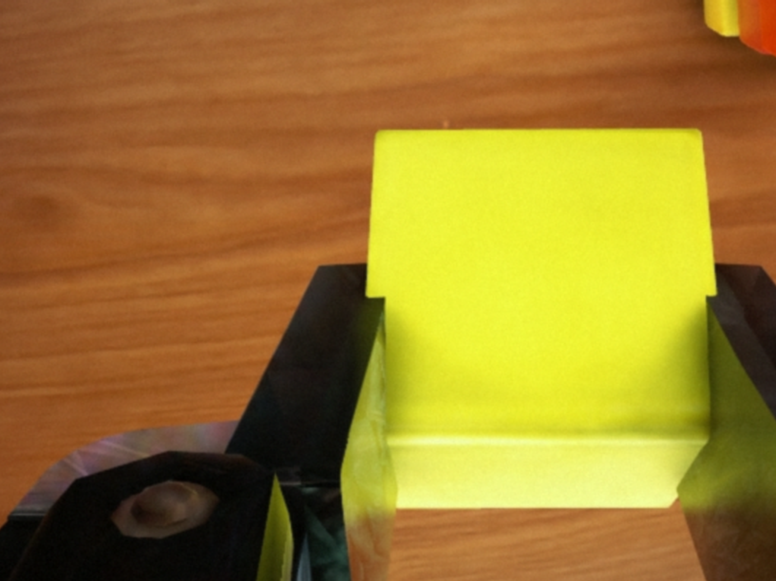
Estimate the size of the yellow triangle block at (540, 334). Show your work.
Real size ≈ 3.6 cm
Endpoints: (540, 130), (540, 507)
Apparent size = 507 − 130 = 377 px
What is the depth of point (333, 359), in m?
0.065
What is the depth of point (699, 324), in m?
0.075
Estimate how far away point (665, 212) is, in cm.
7.9
